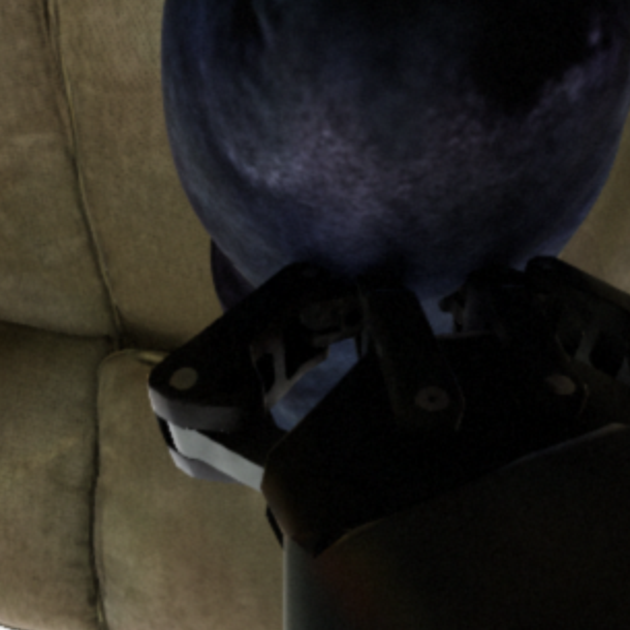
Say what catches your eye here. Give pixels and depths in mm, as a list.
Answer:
- blue pillow (428, 9): 63 mm

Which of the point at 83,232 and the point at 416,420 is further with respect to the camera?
the point at 83,232

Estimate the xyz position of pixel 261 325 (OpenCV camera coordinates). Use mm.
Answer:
(-12, 2, 101)

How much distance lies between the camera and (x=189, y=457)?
9.2cm

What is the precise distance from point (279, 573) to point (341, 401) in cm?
49.0

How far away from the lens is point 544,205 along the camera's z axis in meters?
0.100

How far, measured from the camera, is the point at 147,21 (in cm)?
28.7

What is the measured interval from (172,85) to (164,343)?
1.879ft

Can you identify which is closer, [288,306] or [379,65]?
[379,65]

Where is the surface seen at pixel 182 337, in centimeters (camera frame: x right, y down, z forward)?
(-17.8, 3.4, 60.6)

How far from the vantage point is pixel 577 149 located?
0.277 feet

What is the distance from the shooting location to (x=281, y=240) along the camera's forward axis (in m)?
0.121

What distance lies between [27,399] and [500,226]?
0.616 metres

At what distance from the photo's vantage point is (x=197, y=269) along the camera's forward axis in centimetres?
49.9

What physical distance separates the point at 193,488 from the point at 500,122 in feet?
1.716

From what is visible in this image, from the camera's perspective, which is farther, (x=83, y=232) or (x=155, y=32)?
(x=83, y=232)

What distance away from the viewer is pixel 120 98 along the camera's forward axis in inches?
13.44

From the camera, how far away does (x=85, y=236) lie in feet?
1.591
